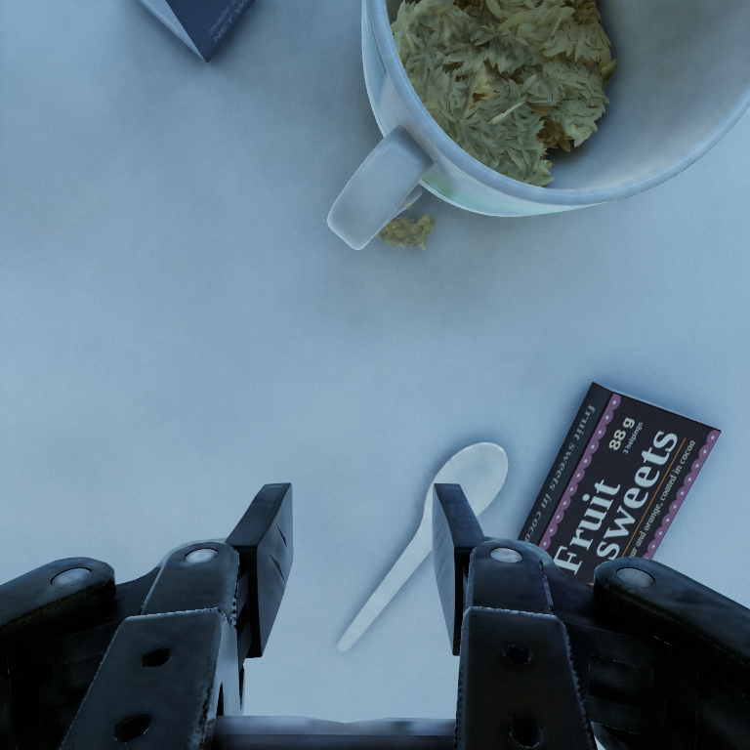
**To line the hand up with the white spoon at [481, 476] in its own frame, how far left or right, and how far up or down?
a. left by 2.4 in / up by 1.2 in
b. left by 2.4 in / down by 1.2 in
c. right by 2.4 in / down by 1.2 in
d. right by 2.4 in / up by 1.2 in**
c

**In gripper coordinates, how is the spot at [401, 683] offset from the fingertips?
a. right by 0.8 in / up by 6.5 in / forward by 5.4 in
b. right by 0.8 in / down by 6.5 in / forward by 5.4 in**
b

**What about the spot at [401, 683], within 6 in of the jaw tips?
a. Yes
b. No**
b

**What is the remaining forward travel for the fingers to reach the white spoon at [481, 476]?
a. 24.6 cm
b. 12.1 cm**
b

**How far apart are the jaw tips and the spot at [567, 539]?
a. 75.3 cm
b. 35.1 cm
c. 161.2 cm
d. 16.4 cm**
d

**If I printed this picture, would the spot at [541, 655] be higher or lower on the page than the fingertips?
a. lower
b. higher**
a

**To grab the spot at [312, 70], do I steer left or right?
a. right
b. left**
b

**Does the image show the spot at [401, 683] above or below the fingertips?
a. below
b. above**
a

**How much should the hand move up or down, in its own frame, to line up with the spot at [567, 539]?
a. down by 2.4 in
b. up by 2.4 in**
a

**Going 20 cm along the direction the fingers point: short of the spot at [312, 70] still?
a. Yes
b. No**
b

